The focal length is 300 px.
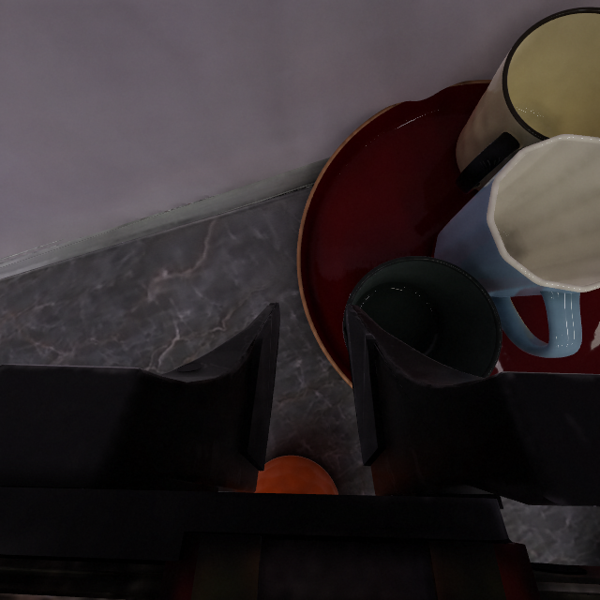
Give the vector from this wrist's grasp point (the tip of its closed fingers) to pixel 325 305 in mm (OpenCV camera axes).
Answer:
(19, 4, 130)

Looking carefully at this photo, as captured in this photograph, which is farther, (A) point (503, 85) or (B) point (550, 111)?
(B) point (550, 111)

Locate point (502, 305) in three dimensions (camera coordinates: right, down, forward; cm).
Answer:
(14.8, 0.4, 21.7)

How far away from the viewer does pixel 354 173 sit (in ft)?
0.913

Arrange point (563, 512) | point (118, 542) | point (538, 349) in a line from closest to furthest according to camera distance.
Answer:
point (118, 542) < point (538, 349) < point (563, 512)

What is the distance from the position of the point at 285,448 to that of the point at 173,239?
0.231m

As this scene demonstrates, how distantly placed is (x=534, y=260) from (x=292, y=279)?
0.197m

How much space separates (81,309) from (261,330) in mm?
293

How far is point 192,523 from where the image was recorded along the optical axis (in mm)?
26

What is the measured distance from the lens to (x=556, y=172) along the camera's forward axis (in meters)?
0.180

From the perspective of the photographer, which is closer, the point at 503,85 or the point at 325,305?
the point at 503,85

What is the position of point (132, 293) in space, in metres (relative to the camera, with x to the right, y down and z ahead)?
(-0.171, -0.006, 0.303)

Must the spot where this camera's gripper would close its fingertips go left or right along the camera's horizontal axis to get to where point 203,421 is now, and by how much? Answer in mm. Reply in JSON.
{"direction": "left", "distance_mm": 23}

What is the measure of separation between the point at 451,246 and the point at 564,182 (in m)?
0.072

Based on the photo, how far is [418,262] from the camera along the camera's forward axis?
0.190 meters

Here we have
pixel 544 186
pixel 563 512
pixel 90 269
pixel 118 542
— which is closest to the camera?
pixel 118 542

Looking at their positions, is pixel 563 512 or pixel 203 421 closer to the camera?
pixel 203 421

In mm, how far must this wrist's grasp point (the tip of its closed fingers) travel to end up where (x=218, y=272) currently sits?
176

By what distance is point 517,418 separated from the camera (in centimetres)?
3.2

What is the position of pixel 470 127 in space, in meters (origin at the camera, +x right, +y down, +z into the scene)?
(0.134, -0.135, 0.234)

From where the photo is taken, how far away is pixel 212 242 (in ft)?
0.975

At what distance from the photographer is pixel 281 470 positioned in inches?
9.51

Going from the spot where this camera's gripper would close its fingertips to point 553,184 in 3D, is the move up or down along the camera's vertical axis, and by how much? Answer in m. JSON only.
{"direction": "up", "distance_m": 0.074}

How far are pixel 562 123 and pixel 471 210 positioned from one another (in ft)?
0.508

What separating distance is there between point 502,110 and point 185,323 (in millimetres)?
302

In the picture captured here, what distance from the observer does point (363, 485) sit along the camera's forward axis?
265 mm

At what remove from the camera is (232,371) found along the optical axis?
0.074 m
